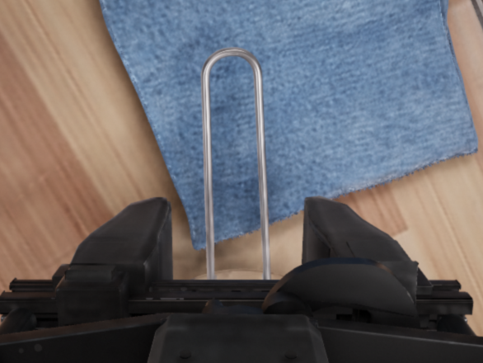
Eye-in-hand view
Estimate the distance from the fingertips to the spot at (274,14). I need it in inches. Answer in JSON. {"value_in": 2.7}
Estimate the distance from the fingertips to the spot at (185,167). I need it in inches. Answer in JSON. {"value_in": 1.1}
